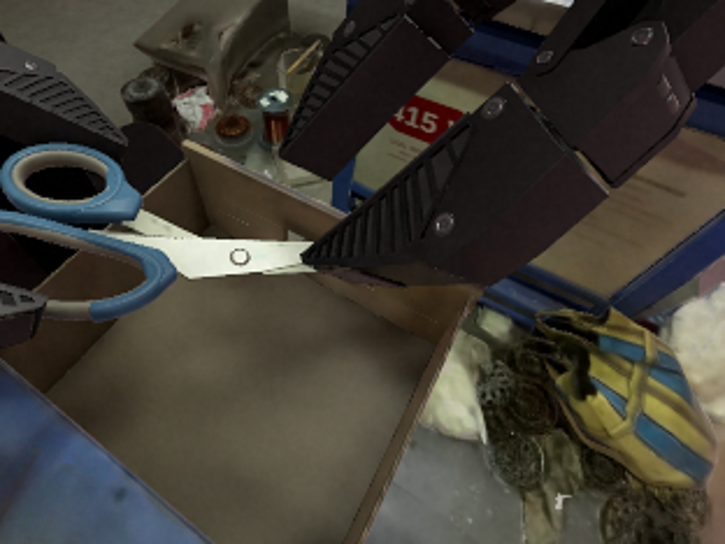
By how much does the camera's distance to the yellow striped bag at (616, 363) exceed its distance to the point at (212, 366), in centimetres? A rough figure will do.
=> 50 cm
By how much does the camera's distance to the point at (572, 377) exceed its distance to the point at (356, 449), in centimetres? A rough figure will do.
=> 51 cm
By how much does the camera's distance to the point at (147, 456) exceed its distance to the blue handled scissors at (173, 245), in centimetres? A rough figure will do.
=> 10 cm
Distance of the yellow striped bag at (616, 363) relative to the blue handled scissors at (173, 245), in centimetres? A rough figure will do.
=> 83 cm
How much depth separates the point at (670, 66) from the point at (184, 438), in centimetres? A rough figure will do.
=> 18 cm
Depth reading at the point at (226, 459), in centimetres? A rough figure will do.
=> 26 cm
